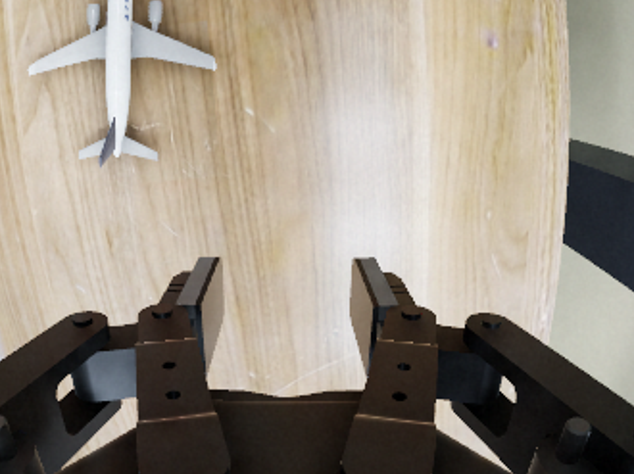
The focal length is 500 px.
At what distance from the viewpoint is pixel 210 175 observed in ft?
1.049

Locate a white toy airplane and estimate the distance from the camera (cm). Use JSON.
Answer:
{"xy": [118, 47], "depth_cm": 26.8}

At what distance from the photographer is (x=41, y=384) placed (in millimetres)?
84

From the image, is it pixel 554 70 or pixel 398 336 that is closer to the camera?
pixel 398 336

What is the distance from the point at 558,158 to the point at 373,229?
145 mm

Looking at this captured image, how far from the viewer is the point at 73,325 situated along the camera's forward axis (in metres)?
0.103

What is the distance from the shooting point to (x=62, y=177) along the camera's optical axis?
0.315m

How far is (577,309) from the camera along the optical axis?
1365mm

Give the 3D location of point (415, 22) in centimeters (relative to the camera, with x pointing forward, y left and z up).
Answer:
(29.5, -6.5, 13.7)

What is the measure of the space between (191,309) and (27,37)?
280 mm

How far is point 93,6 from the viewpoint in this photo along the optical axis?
269 millimetres

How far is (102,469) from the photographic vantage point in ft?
0.213

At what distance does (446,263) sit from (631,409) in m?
0.273

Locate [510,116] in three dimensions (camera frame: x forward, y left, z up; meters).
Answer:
(0.316, -0.133, 0.081)

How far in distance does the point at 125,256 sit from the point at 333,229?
0.483 feet

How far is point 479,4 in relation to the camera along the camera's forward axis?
292 millimetres

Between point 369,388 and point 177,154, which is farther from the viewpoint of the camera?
point 177,154

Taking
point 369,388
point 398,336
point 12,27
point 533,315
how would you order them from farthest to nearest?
1. point 533,315
2. point 12,27
3. point 398,336
4. point 369,388
